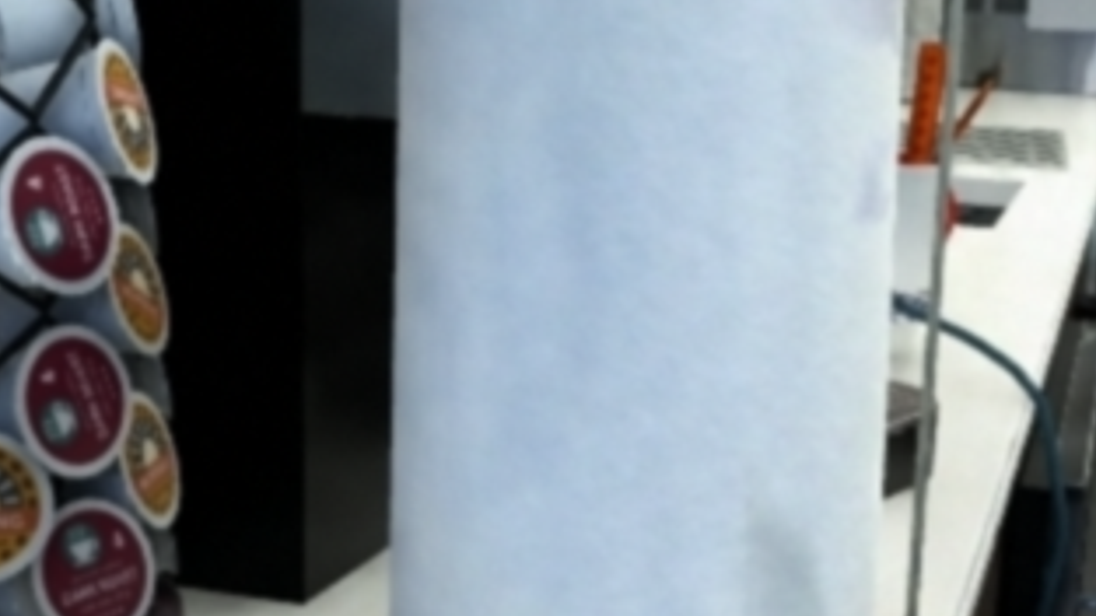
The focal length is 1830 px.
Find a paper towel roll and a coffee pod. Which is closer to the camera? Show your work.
Paper towel roll: at (551, 477), depth ~ 49.1 cm
Coffee pod: at (54, 246), depth ~ 59.0 cm
Depths: 49.1 < 59.0
Closer to the camera: paper towel roll
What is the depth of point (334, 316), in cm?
75.1
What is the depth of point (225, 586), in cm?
75.7
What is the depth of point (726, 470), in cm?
49.4
